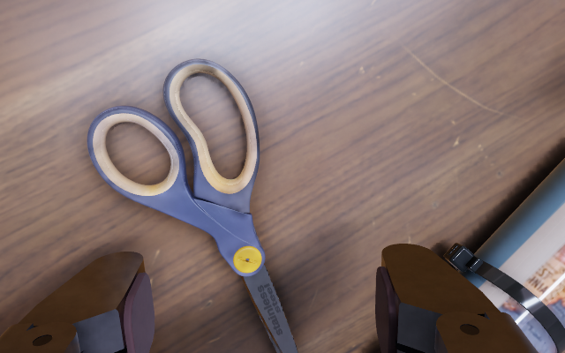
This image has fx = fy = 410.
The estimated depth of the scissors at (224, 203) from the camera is 8.5 inches.
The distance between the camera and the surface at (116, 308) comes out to 5.3 inches.
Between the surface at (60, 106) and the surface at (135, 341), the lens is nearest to the surface at (135, 341).
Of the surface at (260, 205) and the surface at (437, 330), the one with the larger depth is the surface at (260, 205).
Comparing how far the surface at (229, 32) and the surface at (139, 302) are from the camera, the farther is the surface at (229, 32).
